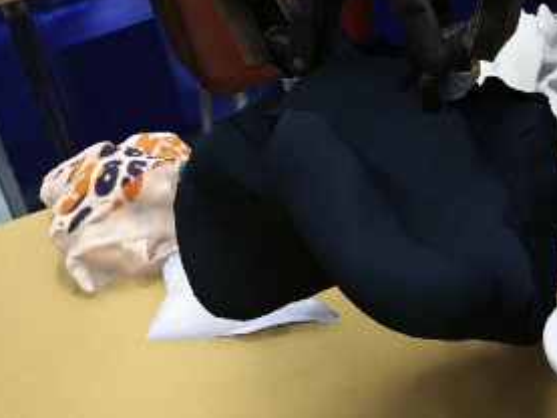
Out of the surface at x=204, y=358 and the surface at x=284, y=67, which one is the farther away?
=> The more distant is the surface at x=204, y=358.
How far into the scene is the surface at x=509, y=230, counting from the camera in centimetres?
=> It's 33.7 cm away.
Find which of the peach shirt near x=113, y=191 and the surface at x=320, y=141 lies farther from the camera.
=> The peach shirt near x=113, y=191 lies farther out.
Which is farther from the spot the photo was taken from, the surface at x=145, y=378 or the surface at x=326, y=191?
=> The surface at x=145, y=378 is further away.
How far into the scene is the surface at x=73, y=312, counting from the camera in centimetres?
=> The surface at x=73, y=312 sits about 66.2 cm away.
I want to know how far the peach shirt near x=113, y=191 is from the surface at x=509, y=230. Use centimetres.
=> approx 40.1 cm
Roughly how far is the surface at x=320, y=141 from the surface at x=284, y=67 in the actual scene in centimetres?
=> My estimate is 7.1 cm.
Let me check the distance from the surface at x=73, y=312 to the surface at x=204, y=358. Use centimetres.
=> Best guess: 13.9 cm.
